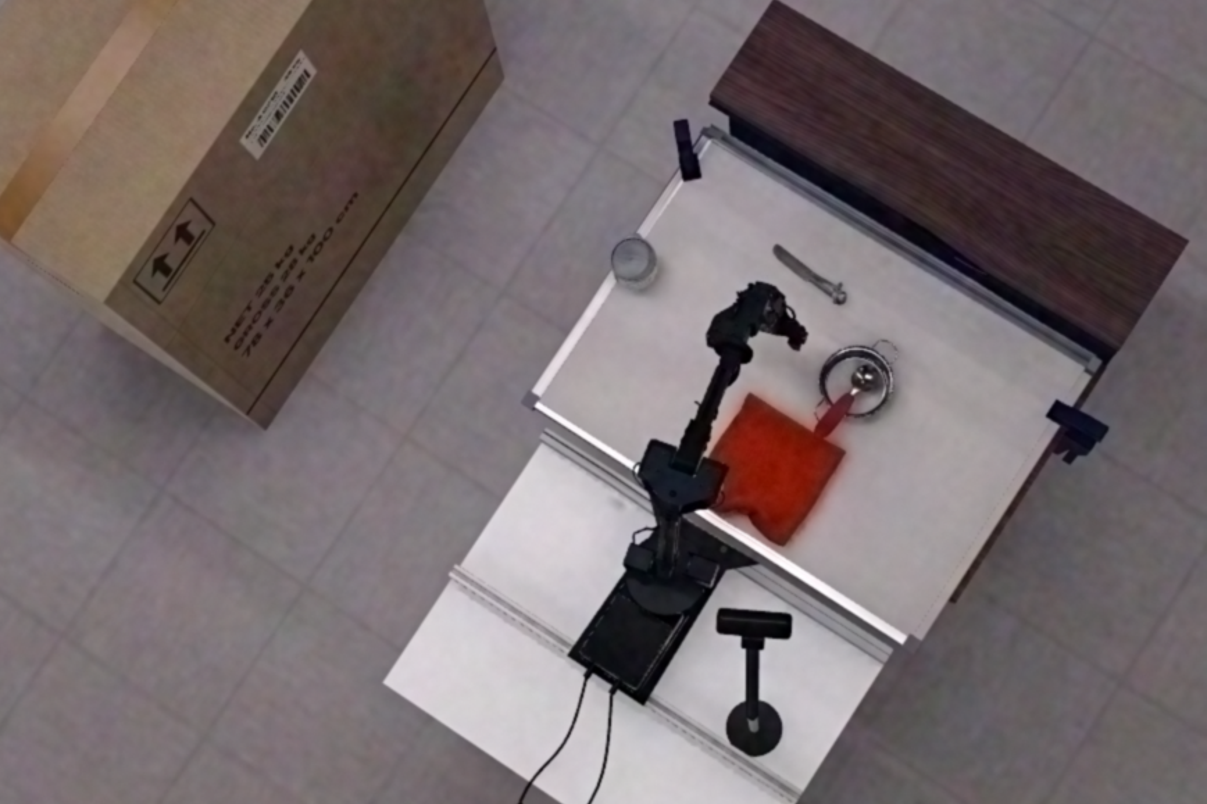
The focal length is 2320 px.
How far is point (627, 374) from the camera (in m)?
3.207
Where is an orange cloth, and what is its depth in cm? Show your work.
Position in the image: (761, 449)
Endpoints: (716, 442), (815, 502)
Apparent size = √((815 - 716)² + (502 - 442)²) = 116 px
True size ≈ 15.7 cm
Distance from the camera = focal length × true size / apparent size = 2320 × 15.7 / 116 = 314.0 cm
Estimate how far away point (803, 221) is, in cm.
321.6
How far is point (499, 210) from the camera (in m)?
4.034
